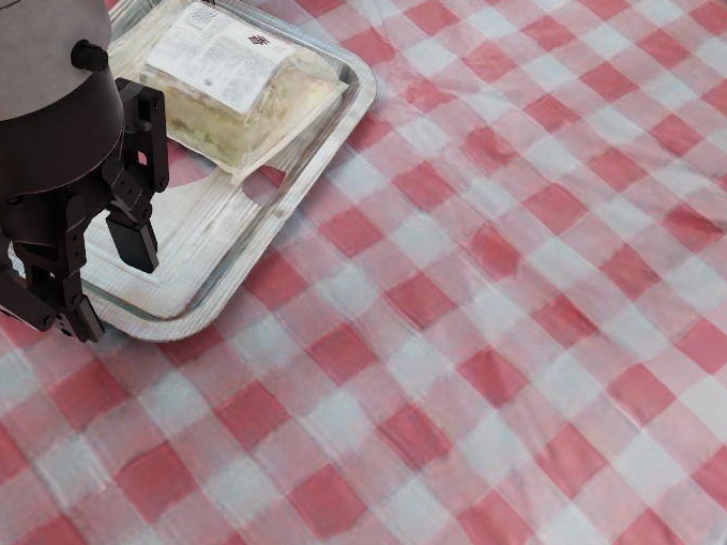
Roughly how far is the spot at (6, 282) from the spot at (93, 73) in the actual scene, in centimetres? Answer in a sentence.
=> Measured point to point, the spot at (6, 282) and the spot at (93, 73) are 10.2 centimeters apart.
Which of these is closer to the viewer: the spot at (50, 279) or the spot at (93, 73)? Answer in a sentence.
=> From the camera's viewpoint, the closer of the spot at (50, 279) and the spot at (93, 73) is the spot at (93, 73).
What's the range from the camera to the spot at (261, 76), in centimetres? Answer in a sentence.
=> Relative to the camera, the spot at (261, 76) sits at a depth of 56.5 centimeters.
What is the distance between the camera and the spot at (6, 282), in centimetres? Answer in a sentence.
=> The camera's distance to the spot at (6, 282) comes out to 41.1 centimeters.
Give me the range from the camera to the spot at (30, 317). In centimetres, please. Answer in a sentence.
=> Relative to the camera, the spot at (30, 317) sits at a depth of 43.5 centimeters.
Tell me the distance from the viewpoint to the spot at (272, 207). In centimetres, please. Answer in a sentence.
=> From the lens, the spot at (272, 207) is about 56.9 centimeters away.
